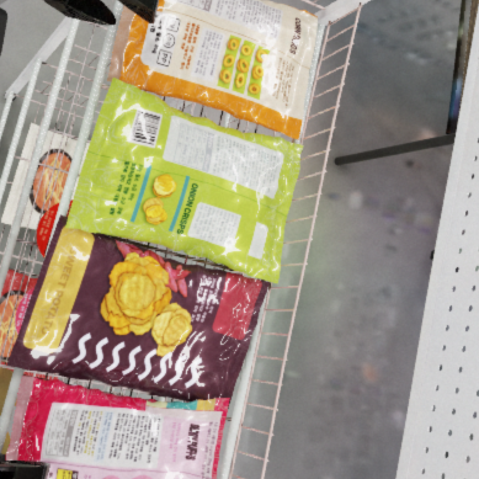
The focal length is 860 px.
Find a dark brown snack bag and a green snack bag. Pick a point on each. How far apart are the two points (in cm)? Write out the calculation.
Dark brown snack bag: at (127, 335), depth ≈ 88.8 cm
Green snack bag: at (206, 181), depth ≈ 92.8 cm
Offset across the image ≈ 17.6 cm
Depth offset = 92.8 - 88.8 = 4.0 cm
Straight-line distance = √(offset across the image² + depth offset²) = √(17.6² + 4.0²) = 18.0 cm
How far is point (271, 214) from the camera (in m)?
0.989
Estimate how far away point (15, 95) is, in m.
1.668
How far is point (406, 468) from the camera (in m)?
0.681
